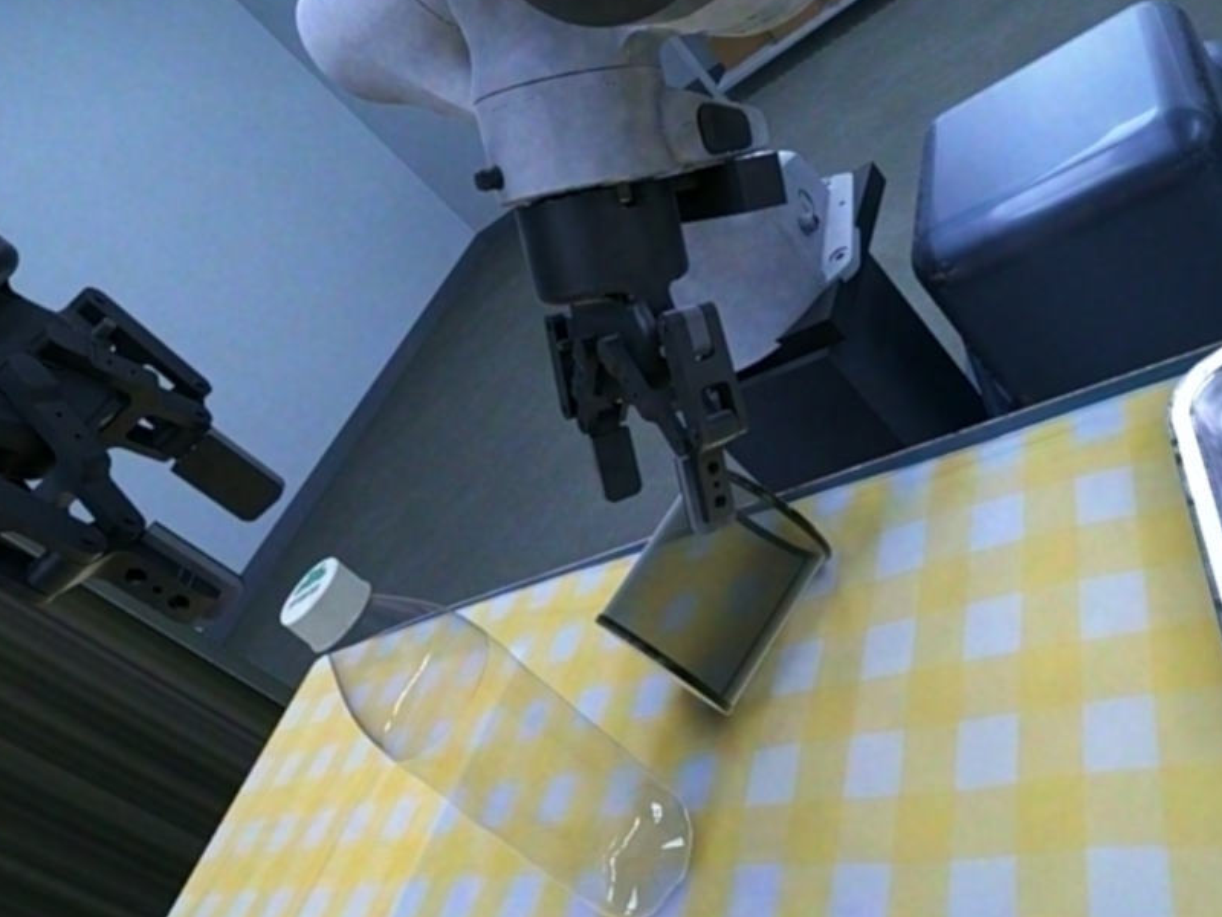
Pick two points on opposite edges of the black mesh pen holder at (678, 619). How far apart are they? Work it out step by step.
Actual size ≈ 9.9 cm
Opposite edges: (659, 669), (778, 496)
Size in pixels = √((778 − 659)² + (669 − 496)²) = 210 px
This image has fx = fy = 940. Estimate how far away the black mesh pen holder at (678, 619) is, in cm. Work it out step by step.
Distance = focal length × actual size / size in pixels = 940 × 9.9 / 210 = 44.3 cm
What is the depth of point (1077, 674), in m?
0.372
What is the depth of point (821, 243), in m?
0.725
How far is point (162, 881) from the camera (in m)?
1.095
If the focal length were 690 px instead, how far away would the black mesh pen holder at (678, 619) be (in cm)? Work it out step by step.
Distance = focal length × actual size / size in pixels = 690 × 9.9 / 210 = 32.5 cm
